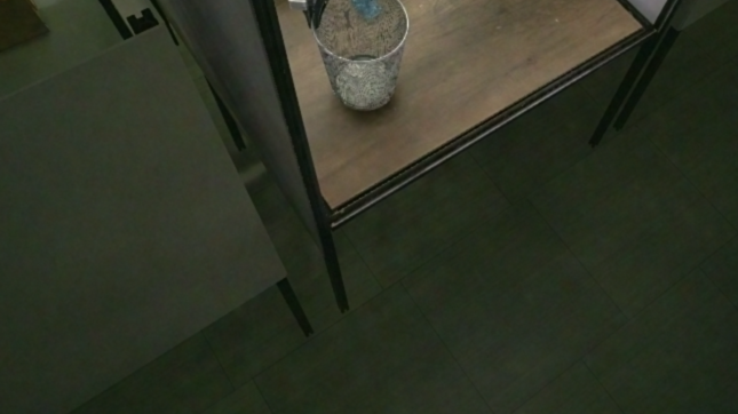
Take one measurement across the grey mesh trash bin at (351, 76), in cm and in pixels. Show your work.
Physical size ~ 22.8 cm
Edge pixels: (322, 60), (409, 30)
Size in pixels = sqrt((409 - 322)**2 + (60 - 30)**2) = 92 px
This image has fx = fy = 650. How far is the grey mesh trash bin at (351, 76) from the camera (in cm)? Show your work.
Depth = focal length * physical size / size in pixels = 650 * 22.8 / 92 = 161.1 cm
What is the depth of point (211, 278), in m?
1.425
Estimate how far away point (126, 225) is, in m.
1.075
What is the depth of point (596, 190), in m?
2.595
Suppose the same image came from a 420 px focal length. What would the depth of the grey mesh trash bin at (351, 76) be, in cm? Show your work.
Depth = focal length * physical size / size in pixels = 420 * 22.8 / 92 = 104.1 cm
